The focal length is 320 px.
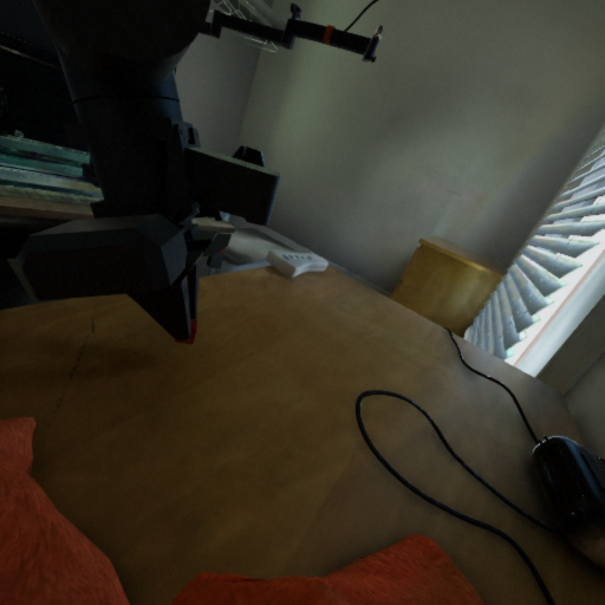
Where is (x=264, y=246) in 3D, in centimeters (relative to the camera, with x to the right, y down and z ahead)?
(-24.0, -35.0, 200.0)

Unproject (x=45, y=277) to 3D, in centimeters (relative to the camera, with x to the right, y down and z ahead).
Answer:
(-10.9, -1.1, 13.6)

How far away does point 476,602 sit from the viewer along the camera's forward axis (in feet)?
0.531

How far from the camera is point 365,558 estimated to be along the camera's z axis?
0.559 ft

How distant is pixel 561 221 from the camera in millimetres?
1236

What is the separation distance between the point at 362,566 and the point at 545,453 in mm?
235

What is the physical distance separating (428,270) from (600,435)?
139.1 cm

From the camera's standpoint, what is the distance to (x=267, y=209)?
0.657ft

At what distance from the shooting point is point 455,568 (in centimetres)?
17.5

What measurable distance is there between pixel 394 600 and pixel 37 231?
630 millimetres

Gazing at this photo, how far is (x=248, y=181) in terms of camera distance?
19.0 centimetres

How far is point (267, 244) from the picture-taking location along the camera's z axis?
207.2cm

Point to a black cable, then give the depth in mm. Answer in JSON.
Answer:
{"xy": [516, 508], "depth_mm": 244}

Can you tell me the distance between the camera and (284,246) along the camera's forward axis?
2.159 metres

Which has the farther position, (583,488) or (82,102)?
(583,488)

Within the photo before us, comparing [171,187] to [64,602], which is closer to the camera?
[64,602]

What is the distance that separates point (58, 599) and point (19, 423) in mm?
77

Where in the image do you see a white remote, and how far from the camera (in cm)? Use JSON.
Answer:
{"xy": [298, 265], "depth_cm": 52.1}

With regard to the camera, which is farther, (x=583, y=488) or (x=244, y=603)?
(x=583, y=488)
